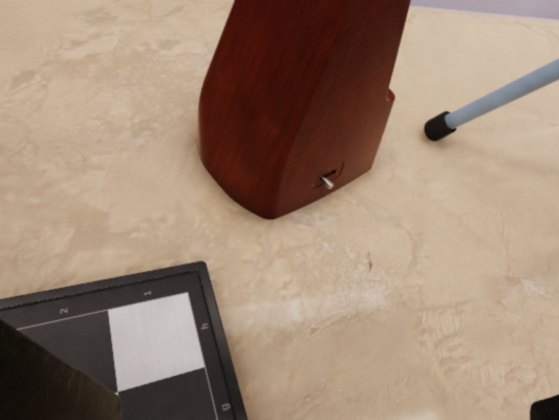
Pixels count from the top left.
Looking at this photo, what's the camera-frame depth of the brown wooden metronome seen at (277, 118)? About 208 millimetres
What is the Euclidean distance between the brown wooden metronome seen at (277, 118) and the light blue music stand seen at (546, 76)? About 185 millimetres
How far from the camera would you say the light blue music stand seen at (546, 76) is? About 263 millimetres
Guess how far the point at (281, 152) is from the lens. About 212 millimetres
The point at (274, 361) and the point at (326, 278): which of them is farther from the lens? The point at (326, 278)
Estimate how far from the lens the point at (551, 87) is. About 446 millimetres
